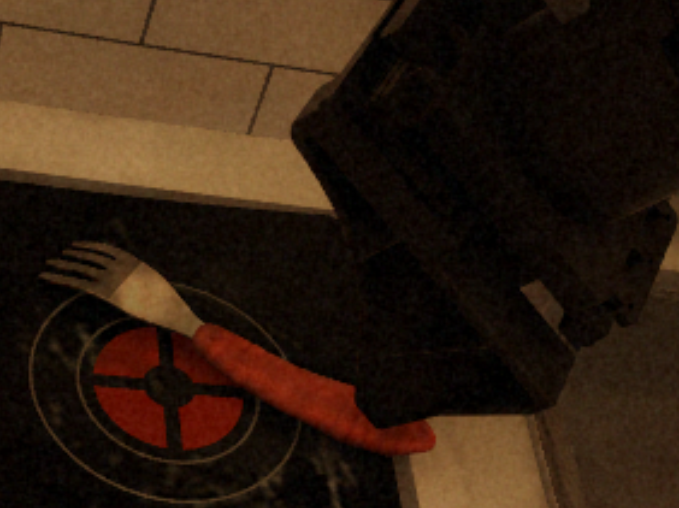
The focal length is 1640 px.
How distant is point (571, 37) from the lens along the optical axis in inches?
15.65

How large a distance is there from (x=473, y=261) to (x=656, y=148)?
0.191ft

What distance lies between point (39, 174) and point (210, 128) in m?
0.08

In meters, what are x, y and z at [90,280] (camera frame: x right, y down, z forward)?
(-0.083, 0.009, 0.543)

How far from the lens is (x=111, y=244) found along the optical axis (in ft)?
1.83

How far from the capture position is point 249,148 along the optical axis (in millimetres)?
619

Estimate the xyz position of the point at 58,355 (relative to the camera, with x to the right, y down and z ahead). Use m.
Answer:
(-0.089, 0.032, 0.518)

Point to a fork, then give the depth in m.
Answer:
(155, 309), 0.533 m

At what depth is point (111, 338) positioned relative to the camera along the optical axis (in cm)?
52.9

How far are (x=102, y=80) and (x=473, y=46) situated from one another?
21.6cm

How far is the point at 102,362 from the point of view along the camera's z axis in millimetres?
521

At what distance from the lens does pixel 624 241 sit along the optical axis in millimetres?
432

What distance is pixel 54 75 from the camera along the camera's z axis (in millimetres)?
589

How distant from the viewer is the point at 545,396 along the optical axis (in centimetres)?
42.5

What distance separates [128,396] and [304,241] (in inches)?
4.06
